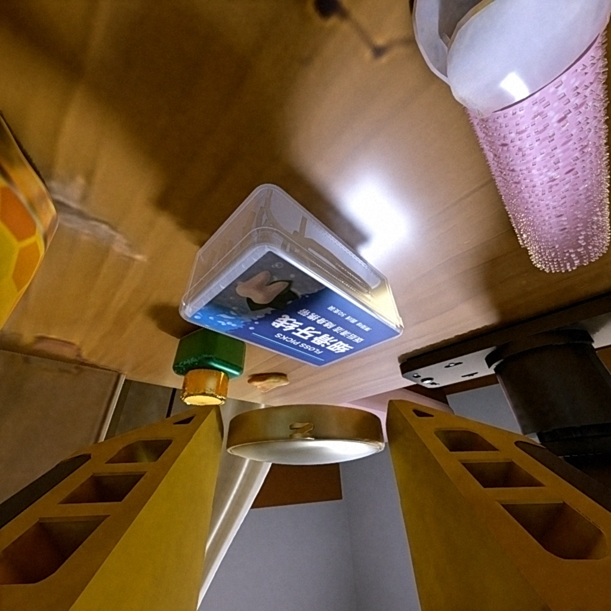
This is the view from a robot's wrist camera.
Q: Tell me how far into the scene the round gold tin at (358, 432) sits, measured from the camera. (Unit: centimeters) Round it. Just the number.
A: 8
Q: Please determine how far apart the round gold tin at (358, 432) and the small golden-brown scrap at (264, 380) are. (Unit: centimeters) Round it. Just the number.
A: 20
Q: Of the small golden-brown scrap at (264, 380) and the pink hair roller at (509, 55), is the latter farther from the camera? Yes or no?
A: no
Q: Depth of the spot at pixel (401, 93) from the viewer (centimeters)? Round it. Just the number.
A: 8
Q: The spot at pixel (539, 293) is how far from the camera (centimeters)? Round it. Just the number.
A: 17
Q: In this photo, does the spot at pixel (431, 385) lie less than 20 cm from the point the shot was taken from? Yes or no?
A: no
